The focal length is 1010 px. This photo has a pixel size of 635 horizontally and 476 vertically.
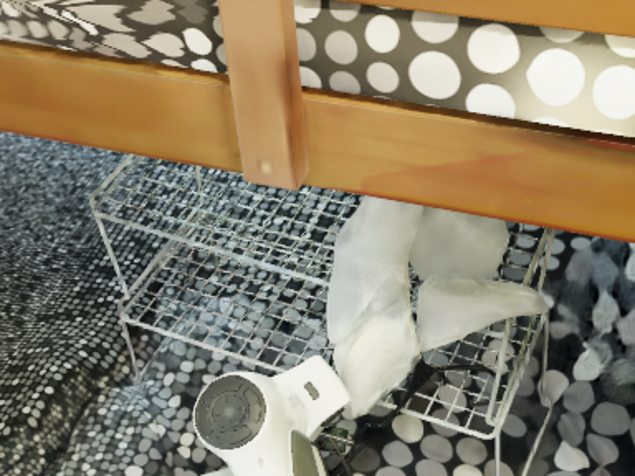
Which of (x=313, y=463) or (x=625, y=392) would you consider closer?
(x=313, y=463)

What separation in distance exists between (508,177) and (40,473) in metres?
0.915

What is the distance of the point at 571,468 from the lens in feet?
4.539

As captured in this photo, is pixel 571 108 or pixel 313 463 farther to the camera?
pixel 313 463

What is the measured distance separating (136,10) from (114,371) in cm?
87.7

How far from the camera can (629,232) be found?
31.22 inches

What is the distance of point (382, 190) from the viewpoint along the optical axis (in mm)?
851

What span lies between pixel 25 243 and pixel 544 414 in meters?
0.918

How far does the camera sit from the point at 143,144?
91.1 centimetres

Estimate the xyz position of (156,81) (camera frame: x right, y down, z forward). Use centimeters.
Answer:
(-13.5, -13.1, 85.5)

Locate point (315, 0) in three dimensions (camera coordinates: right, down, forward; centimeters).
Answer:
(-0.2, -17.8, 76.0)

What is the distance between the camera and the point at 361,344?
108.0cm

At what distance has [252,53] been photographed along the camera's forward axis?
76.1 cm

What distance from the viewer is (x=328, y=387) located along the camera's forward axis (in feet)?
3.487

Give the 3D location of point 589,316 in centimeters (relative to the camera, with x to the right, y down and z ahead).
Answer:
(42.4, 12.3, 157.7)

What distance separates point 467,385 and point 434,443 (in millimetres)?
113

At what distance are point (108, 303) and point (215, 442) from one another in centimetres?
78.4

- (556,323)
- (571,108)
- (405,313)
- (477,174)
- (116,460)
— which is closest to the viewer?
(571,108)

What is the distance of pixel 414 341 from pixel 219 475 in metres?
0.262

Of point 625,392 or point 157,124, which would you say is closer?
point 157,124

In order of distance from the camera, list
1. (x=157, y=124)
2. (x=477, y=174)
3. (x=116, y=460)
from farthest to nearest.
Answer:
(x=116, y=460) → (x=157, y=124) → (x=477, y=174)

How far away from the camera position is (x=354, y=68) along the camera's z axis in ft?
2.531

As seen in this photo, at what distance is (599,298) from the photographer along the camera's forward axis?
5.261 feet
